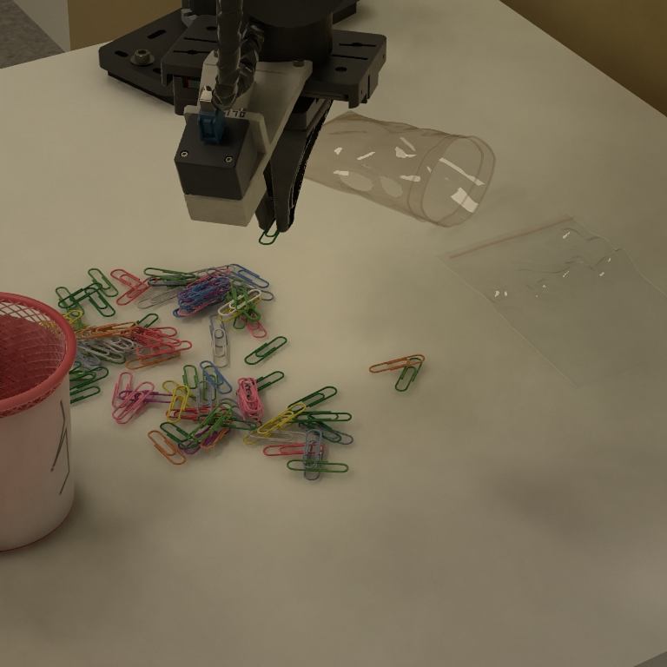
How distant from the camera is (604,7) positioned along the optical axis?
1.38 metres

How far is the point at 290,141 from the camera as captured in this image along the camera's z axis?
1.02 m

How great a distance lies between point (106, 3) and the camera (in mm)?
2136

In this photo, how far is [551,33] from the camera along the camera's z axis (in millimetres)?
1438

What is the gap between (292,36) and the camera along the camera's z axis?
99.4cm

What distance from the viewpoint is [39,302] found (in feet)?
3.24

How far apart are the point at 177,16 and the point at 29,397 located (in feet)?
1.72

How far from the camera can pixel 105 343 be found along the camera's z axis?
1.11 meters

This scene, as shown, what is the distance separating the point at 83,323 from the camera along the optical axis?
1136 millimetres

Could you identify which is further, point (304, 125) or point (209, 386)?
point (209, 386)

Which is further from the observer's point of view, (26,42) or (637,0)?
(26,42)

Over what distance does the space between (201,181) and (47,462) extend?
0.15 meters

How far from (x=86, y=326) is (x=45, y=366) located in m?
0.13

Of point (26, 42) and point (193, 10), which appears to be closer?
point (193, 10)

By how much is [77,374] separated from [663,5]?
47.0 centimetres

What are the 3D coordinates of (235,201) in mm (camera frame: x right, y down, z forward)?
(-45, -61, 954)

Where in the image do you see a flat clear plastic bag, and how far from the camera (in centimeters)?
(597,329), 114.2 centimeters

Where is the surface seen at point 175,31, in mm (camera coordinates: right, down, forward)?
(-106, -201, 1379)
